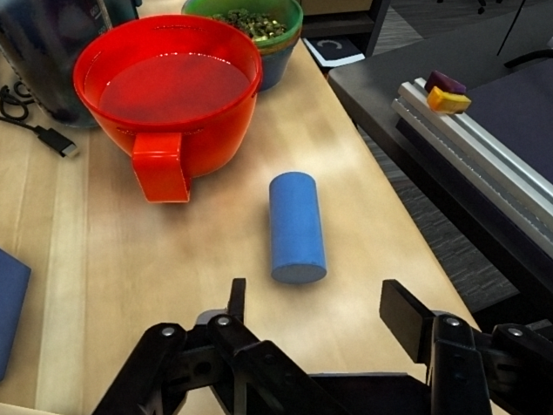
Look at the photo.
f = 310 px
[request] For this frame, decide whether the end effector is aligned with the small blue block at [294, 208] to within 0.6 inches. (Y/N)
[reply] N
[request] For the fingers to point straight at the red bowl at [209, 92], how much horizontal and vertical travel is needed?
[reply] 2.7 inches to the left, 4.7 inches up
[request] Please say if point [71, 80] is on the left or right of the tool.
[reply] left
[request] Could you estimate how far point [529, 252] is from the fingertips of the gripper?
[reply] 7.4 inches
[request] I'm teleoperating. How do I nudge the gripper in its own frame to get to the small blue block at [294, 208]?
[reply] 0.1 inches to the left, 1.2 inches up, 2.4 inches forward
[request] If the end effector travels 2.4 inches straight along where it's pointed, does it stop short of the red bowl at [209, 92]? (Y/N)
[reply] Y
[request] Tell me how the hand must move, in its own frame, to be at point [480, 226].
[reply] 6.1 inches to the right, 0.4 inches up, 3.5 inches forward
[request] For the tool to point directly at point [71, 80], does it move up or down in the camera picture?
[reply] up
